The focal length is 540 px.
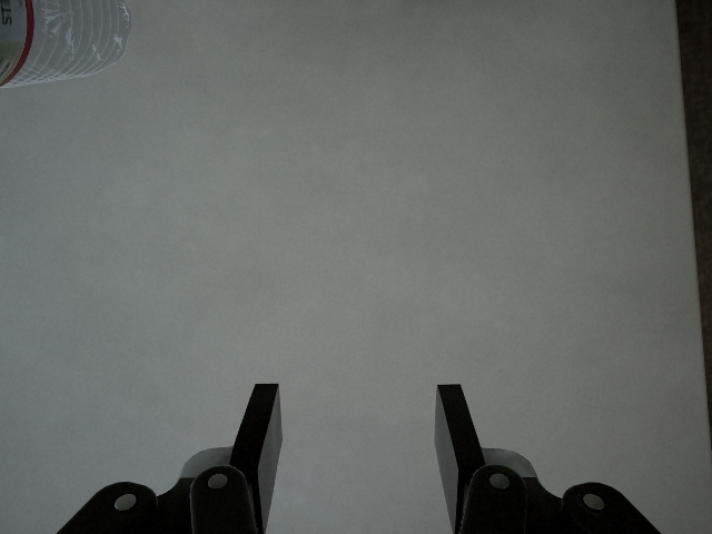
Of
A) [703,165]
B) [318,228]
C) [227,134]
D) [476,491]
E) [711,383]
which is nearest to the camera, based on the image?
[476,491]

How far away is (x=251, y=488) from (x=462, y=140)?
0.231 meters

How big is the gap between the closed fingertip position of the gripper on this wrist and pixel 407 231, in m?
0.172

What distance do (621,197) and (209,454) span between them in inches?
10.92

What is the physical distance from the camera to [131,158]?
309 mm

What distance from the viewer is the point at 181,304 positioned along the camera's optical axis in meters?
0.344

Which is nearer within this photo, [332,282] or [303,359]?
[332,282]

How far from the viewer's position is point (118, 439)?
386 mm

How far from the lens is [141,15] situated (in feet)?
0.919

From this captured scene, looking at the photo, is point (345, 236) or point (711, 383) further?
point (711, 383)

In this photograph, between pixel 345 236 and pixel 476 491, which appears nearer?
pixel 476 491

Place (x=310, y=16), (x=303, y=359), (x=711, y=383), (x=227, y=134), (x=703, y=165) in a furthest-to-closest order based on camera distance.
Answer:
(x=711, y=383) > (x=703, y=165) > (x=303, y=359) > (x=227, y=134) > (x=310, y=16)

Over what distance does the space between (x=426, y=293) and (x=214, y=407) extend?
0.169 meters

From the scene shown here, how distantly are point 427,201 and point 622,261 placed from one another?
0.416ft

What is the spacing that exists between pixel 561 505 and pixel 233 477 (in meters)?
0.072

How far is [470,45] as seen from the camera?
284mm

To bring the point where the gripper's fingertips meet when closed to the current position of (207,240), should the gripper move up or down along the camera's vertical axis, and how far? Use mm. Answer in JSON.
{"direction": "up", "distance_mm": 59}

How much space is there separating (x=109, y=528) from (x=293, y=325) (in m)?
0.243

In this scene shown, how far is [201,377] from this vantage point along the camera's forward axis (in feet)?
1.198

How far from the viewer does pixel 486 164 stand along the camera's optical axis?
30.8 centimetres

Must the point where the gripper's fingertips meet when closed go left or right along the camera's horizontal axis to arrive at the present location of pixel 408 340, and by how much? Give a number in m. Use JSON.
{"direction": "right", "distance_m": 0.034}

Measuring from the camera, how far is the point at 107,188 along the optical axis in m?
0.316

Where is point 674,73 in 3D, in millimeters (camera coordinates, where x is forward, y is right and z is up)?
(288, 171, 104)

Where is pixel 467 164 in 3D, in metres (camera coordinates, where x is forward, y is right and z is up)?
(0.308, 0.064, 0.059)

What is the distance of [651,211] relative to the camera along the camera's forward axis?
1.041ft

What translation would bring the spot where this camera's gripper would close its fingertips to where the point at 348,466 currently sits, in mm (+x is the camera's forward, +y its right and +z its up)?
(227, -6, -104)

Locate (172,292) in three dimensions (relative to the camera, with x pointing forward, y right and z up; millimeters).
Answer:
(341, -116, -16)
